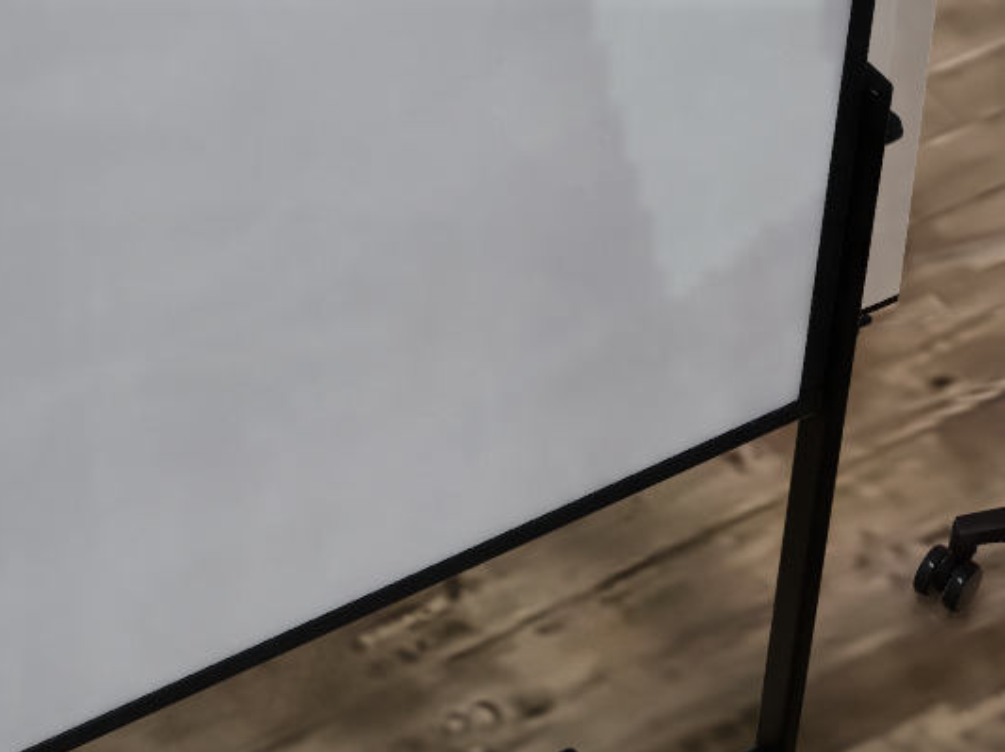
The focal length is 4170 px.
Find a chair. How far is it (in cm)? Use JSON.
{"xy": [936, 566], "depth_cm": 413.9}
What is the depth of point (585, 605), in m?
4.15
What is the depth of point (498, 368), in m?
2.95
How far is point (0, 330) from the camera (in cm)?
262.9
